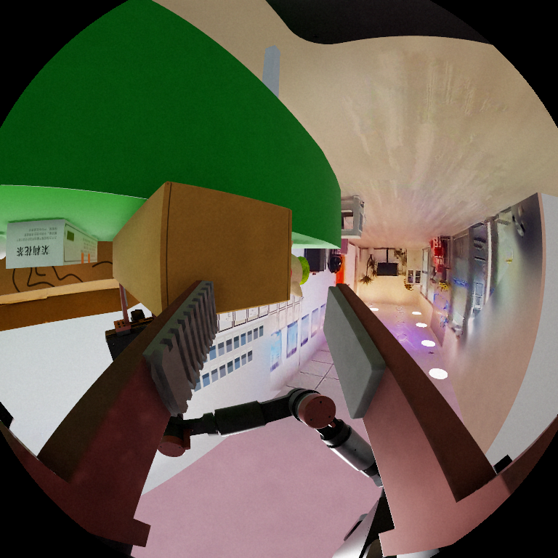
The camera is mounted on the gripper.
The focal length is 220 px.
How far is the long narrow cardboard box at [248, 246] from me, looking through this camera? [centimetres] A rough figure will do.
11 cm

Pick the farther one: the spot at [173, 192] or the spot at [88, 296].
the spot at [88, 296]

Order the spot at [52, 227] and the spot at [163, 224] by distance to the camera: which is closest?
the spot at [163, 224]

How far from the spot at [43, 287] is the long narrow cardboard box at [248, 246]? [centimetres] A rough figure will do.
32 cm

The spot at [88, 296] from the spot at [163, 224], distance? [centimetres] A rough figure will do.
65 cm

